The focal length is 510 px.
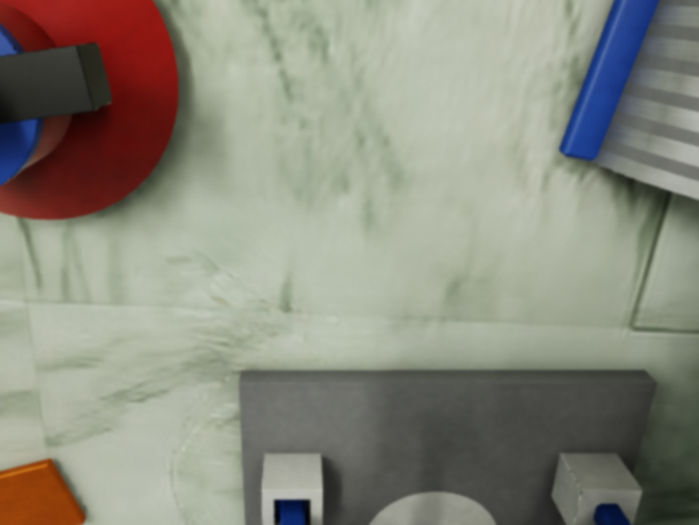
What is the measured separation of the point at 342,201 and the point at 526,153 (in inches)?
3.39

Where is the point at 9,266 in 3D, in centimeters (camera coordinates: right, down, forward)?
(-16.6, 0.1, 23.6)

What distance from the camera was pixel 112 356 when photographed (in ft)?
0.870

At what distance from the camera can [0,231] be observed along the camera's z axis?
228 millimetres

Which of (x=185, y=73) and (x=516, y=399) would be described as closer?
(x=185, y=73)

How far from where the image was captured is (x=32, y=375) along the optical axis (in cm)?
26.6

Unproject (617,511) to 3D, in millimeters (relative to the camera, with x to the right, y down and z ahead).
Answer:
(127, 115, 286)

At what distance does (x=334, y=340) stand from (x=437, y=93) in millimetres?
133

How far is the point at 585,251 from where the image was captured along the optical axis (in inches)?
10.30

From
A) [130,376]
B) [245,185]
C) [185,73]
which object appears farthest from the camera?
[130,376]

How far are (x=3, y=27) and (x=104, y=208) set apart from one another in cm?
9.4

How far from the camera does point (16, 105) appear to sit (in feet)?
0.465

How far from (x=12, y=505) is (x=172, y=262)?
180 millimetres

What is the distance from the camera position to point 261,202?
0.234m

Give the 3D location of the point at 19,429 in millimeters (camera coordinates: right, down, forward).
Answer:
(-183, 89, 281)

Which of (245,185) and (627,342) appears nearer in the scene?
(245,185)

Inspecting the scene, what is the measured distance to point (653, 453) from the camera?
32.6cm

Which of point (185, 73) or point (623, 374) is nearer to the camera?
point (185, 73)

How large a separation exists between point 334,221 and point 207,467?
165 millimetres

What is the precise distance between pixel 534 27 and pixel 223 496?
11.65 inches

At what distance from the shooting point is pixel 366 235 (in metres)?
0.247

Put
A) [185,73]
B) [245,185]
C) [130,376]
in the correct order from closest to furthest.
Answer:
[185,73] → [245,185] → [130,376]

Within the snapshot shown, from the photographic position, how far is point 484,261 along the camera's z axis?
10.19 inches
